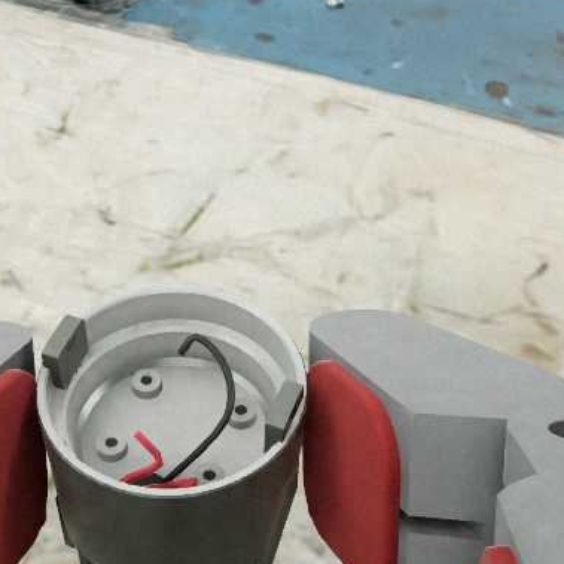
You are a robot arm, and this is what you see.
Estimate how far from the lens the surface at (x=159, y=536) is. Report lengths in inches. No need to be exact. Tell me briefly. Approximately 7 in.
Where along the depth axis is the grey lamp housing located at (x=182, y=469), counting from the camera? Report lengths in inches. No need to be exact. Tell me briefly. 7 in.
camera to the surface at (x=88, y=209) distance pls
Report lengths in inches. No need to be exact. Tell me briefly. The surface at (x=88, y=209) sits about 12 in away.
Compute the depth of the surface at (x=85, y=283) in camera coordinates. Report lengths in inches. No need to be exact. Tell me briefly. Roughly 12 in from the viewpoint.
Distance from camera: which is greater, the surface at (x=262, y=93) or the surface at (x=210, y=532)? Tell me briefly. The surface at (x=262, y=93) is farther.
